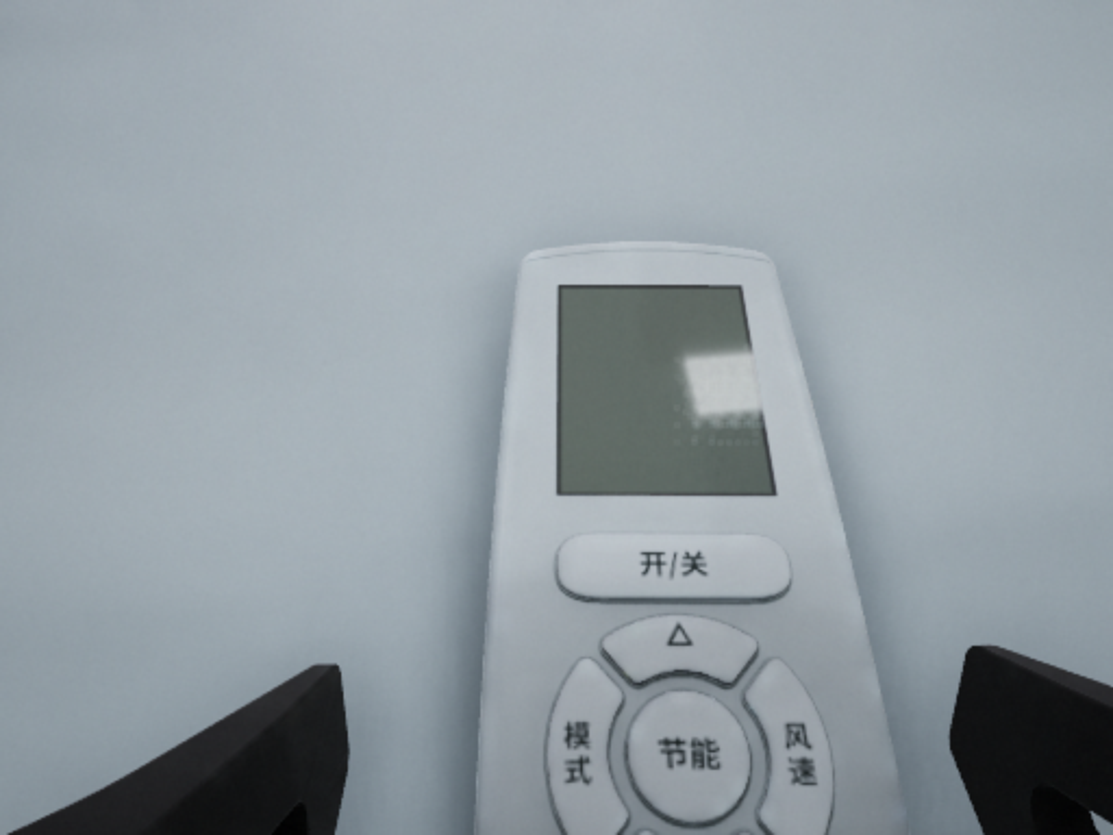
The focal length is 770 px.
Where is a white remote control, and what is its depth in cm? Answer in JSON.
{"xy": [618, 614], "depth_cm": 10.3}
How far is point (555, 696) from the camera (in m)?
0.10
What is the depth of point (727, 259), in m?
0.14
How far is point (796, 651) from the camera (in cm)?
10.0
